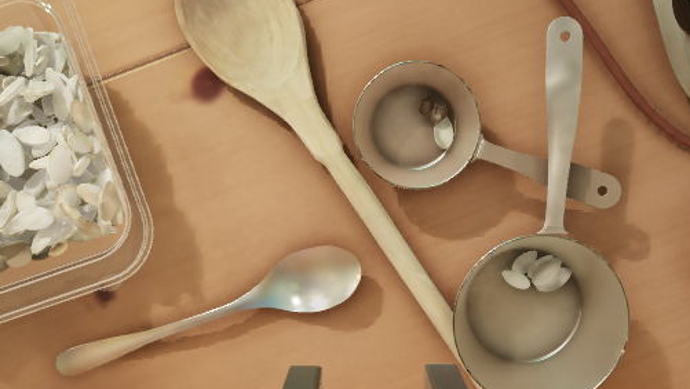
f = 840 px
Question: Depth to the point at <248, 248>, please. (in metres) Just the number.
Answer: 0.435

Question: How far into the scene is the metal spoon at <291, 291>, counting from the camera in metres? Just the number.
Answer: 0.435

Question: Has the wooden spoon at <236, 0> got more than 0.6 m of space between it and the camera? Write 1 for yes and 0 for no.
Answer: 0

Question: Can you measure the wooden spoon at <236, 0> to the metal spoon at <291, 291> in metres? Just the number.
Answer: 0.150

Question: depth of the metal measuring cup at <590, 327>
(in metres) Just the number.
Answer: 0.423

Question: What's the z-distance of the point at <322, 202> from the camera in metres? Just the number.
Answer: 0.433

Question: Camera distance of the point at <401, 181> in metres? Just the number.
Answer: 0.410

